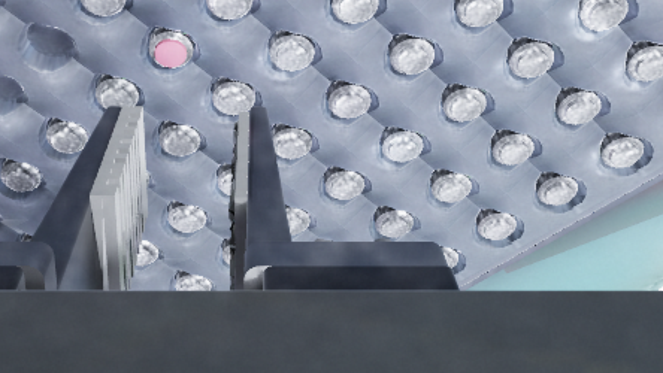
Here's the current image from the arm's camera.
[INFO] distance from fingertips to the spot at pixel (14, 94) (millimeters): 53
